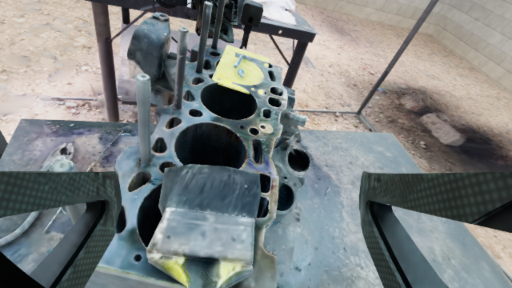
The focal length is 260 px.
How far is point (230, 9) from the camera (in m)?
0.495
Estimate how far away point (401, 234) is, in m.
0.076
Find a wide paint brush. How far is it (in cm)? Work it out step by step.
Pixel: (206, 234)
Edge pixels: (160, 222), (254, 232)
Apparent size = √((254 − 160)² + (232 − 222)²) = 95 px
Actual size ≈ 7.1 cm
Depth = focal length × actual size / apparent size = 260 × 7.1 / 95 = 19.4 cm
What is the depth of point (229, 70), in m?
0.386
